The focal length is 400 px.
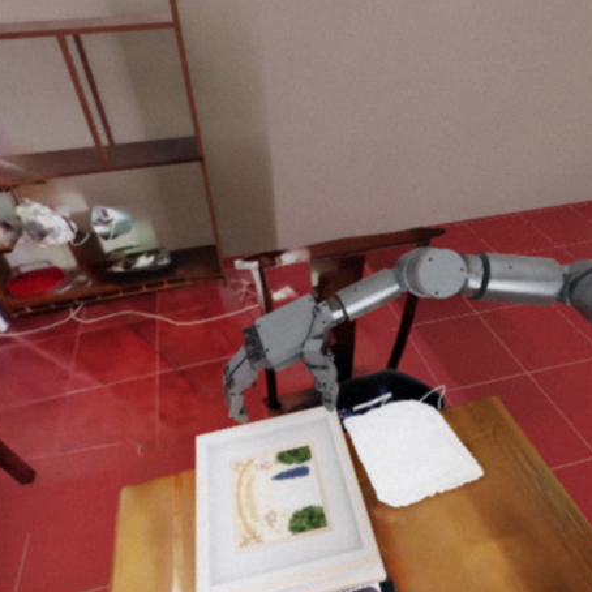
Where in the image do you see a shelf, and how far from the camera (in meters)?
(59, 164), 1.750 meters

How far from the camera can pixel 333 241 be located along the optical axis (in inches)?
33.21

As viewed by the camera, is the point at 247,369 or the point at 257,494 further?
the point at 257,494

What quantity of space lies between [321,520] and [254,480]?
0.13 m

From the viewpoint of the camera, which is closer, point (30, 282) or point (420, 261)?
point (420, 261)

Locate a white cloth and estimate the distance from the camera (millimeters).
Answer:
(414,446), 724 millimeters

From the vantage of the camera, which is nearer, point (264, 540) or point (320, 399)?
point (264, 540)

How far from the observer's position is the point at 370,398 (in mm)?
1022

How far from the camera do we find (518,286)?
566 millimetres

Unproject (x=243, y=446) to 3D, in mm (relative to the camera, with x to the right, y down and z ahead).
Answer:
(-94, 269, 700)

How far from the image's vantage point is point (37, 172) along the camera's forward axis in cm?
169.3

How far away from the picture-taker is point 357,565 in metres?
0.53

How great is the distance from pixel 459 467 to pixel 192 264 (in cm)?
183.8

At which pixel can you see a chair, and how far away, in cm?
[347,266], 90.6 cm

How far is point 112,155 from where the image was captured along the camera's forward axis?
181.1cm

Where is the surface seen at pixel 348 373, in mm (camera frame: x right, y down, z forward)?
(155, 229, 1158)

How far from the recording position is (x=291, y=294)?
2152 mm

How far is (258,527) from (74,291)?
6.222 feet

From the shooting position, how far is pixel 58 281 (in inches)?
81.61

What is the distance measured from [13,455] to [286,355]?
51.80 inches
